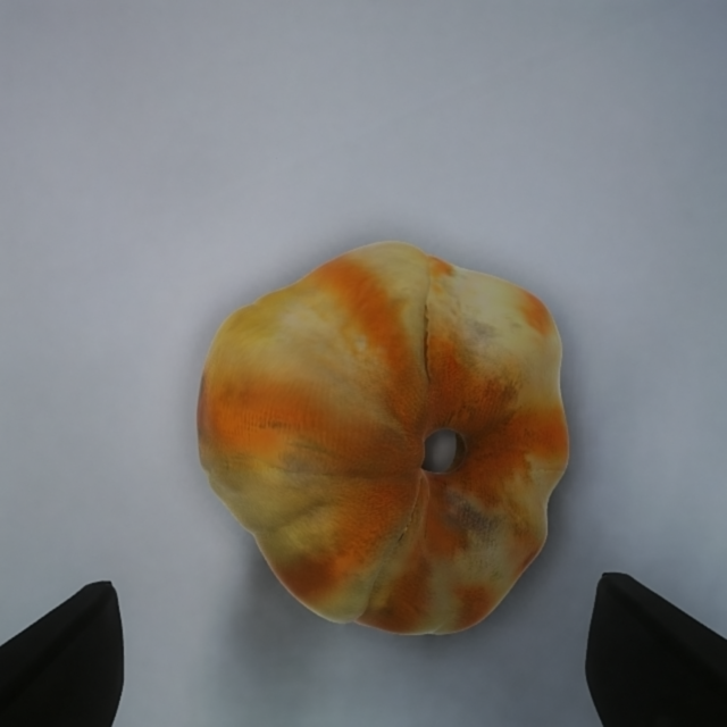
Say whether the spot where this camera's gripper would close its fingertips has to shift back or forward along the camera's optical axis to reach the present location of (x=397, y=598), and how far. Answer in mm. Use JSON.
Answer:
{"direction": "forward", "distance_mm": 50}

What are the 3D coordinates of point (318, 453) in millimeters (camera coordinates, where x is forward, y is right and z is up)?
(140, -10, -20)

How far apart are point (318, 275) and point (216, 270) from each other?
4.0 cm

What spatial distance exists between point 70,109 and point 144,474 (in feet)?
0.358

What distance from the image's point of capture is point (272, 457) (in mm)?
141

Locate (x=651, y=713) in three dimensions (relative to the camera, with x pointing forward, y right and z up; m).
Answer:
(0.090, 0.041, -0.050)

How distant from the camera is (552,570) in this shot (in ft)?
0.641

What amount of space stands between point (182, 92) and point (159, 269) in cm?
5.3

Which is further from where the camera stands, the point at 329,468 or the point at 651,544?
the point at 651,544

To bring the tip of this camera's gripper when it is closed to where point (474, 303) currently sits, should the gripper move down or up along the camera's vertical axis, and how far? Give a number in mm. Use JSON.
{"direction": "up", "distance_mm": 61}

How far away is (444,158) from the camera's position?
19.2 centimetres

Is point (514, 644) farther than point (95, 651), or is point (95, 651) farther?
point (514, 644)

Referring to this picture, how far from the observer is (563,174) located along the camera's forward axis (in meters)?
0.195

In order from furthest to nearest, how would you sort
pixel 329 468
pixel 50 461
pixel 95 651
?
pixel 50 461, pixel 329 468, pixel 95 651

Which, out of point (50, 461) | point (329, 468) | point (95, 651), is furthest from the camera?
point (50, 461)

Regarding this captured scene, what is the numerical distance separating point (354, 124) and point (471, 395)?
90 millimetres

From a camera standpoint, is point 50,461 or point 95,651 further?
point 50,461

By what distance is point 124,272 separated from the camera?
185 millimetres

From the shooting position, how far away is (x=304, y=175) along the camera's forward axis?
0.619ft

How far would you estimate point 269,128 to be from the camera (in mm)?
188

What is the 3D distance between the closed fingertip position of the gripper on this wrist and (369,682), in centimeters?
9.7

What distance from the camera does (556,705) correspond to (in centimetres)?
19.6

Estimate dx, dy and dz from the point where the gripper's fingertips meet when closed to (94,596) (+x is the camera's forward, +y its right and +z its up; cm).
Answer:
(-0.9, -4.2, 0.8)

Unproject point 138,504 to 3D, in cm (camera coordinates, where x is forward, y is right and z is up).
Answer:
(18.6, -6.7, -4.2)

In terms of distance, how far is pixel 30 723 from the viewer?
0.079m

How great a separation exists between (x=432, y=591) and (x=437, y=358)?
60mm

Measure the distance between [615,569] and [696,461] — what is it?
43 mm
